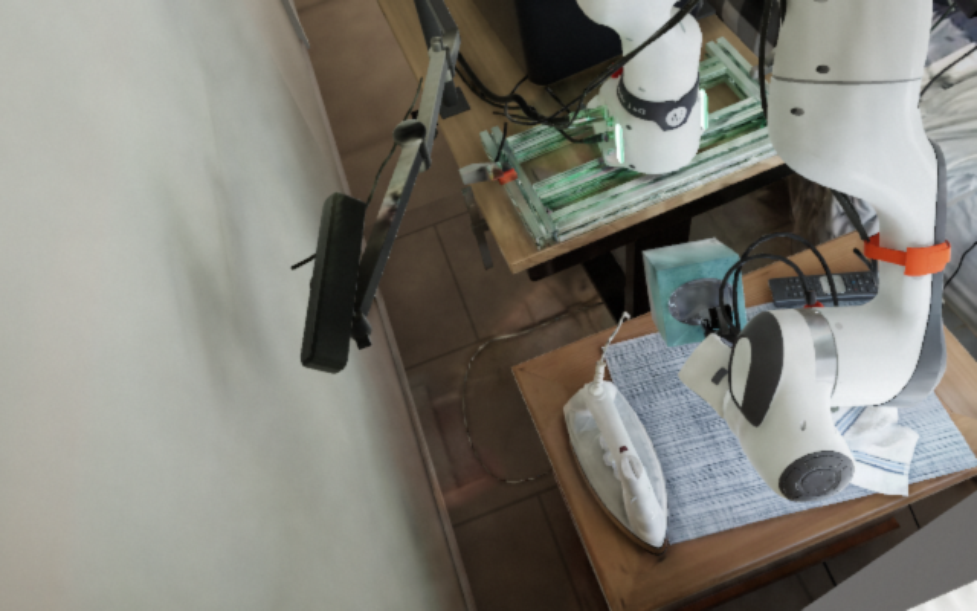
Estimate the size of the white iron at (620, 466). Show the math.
Physical size ≈ 25.0 cm
Opposite edges: (581, 388), (663, 553)
Size in pixels = √((663 − 581)² + (553 − 388)²) = 184 px
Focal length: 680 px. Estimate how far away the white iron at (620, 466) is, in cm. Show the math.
Depth = focal length × physical size / size in pixels = 680 × 25.0 / 184 = 92.4 cm
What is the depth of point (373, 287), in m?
0.729
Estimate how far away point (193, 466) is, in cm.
50.0
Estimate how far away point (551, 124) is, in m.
1.127
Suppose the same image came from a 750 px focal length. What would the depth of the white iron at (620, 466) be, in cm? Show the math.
Depth = focal length × physical size / size in pixels = 750 × 25.0 / 184 = 101.9 cm
